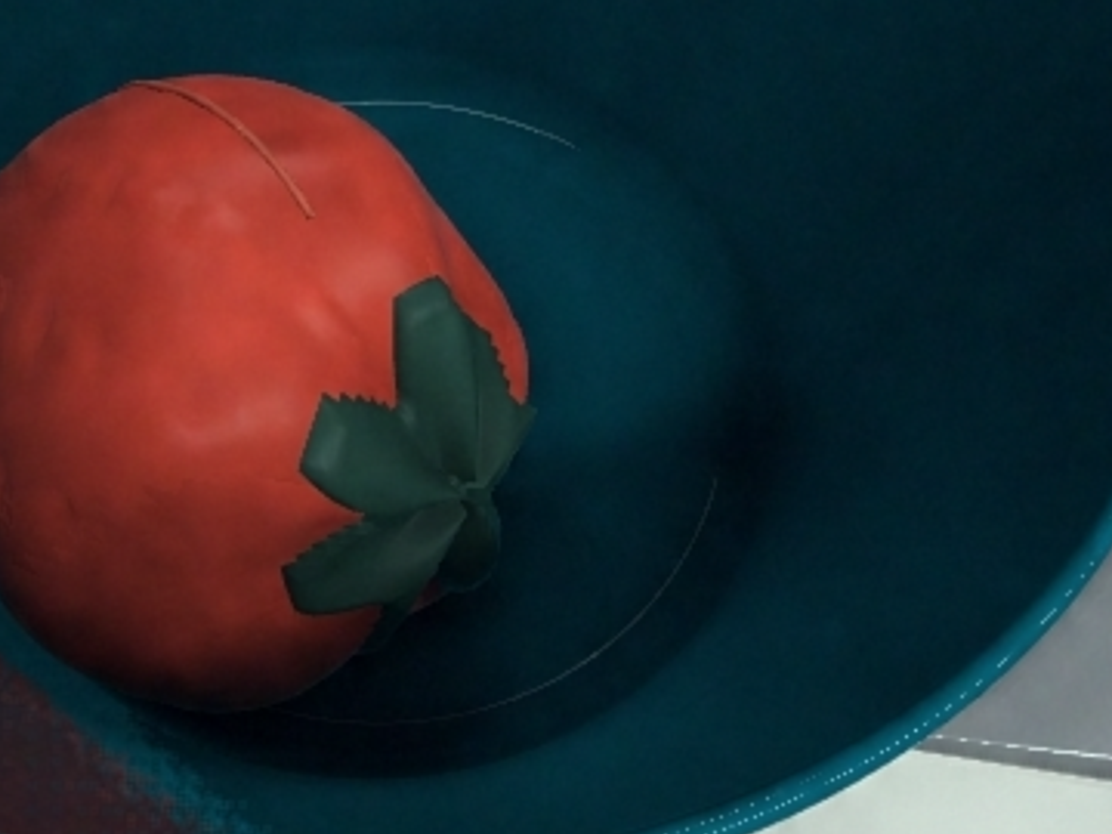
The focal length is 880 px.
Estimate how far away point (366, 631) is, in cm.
8.7
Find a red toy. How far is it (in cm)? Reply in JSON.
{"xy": [137, 276], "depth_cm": 7.0}
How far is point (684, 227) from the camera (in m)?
0.143
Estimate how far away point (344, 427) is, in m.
0.072
